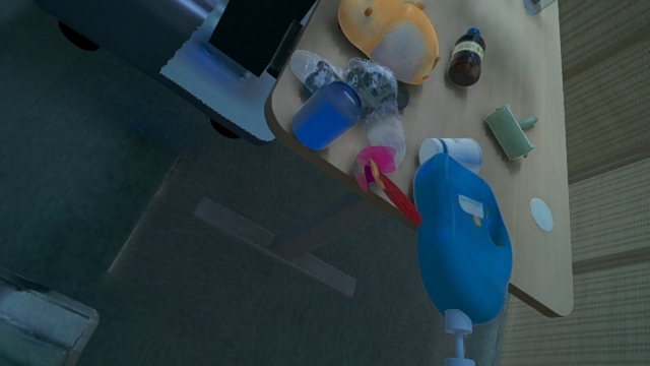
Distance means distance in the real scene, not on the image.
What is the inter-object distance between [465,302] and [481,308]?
23mm

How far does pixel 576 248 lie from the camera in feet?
5.710

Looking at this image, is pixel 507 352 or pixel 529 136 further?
pixel 507 352

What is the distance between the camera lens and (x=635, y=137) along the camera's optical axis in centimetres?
175.5

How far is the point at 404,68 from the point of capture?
0.699 meters

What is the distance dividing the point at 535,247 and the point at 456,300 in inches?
13.30

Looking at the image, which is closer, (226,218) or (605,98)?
(226,218)

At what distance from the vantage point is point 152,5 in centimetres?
96.7

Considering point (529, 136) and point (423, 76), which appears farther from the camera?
point (529, 136)

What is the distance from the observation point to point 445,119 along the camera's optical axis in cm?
78.4

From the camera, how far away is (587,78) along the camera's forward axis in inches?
74.55

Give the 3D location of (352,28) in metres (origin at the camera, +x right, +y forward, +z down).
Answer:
(0.045, 0.670, -0.247)

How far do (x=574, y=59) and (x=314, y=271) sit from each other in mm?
1539

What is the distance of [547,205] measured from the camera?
34.41 inches

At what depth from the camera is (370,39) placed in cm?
67.9

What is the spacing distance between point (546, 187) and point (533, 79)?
1.067ft

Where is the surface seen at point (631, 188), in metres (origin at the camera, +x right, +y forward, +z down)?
(1.236, 1.687, 0.023)
